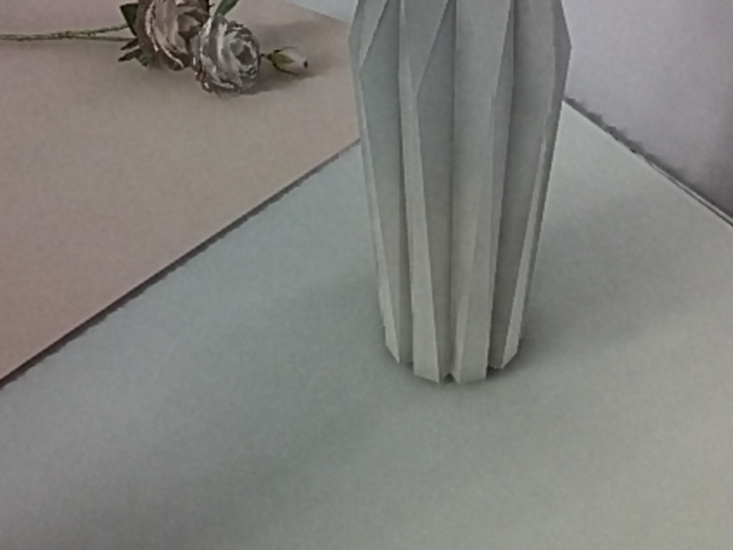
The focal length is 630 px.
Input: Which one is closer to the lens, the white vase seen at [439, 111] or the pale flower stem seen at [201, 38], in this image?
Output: the white vase
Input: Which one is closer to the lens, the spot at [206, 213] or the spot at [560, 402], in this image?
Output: the spot at [560, 402]
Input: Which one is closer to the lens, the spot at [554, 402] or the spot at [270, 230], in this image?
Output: the spot at [554, 402]
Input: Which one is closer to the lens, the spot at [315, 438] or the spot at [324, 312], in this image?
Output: the spot at [315, 438]
